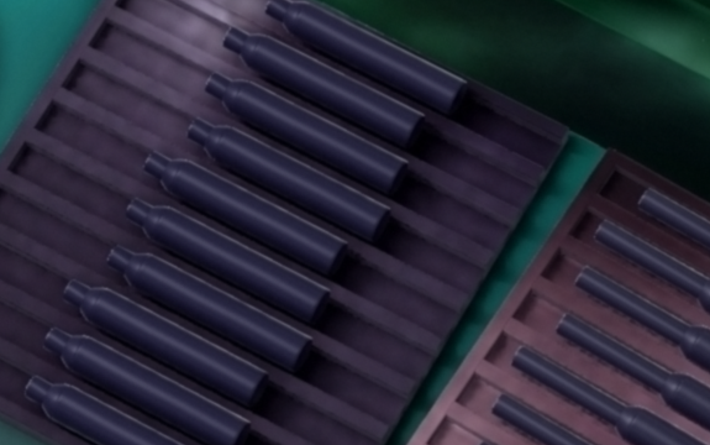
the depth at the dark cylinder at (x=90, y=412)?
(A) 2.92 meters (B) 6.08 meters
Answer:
(A)
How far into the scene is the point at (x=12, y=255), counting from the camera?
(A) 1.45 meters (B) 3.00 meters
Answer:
(B)
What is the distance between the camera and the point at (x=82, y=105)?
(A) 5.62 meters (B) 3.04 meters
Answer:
(B)
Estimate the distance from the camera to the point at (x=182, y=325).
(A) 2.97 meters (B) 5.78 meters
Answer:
(A)
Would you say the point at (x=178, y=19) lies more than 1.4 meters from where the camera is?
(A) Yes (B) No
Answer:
(A)
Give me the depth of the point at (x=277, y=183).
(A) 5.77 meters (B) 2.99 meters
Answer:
(B)
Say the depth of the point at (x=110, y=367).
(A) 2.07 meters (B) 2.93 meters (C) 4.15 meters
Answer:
(B)
